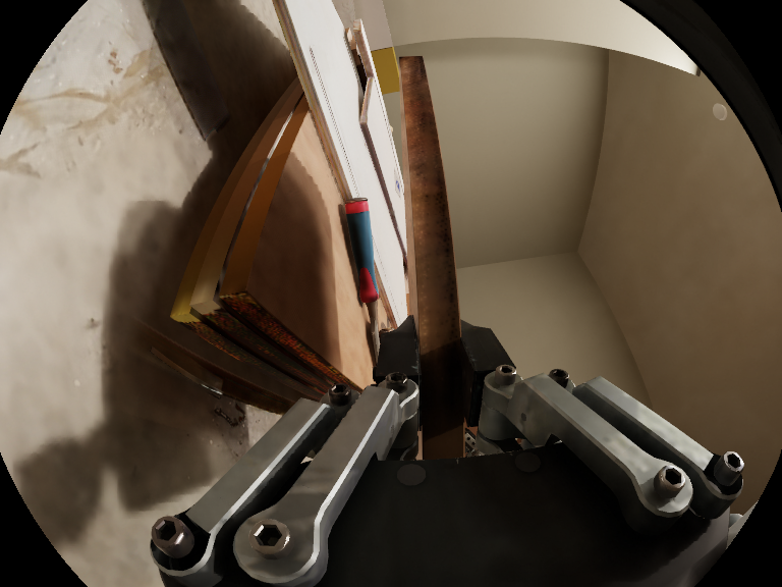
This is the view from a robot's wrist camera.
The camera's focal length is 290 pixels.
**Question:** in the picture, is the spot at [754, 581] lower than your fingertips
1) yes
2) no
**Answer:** 1)

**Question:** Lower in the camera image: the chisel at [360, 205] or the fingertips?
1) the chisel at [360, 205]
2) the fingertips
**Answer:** 2)

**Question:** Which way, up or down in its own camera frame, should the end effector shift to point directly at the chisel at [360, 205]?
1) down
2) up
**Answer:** 2)

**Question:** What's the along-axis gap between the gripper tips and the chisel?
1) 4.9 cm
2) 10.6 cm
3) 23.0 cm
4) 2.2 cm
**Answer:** 3)

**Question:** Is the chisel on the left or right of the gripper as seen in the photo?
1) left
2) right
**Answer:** 1)

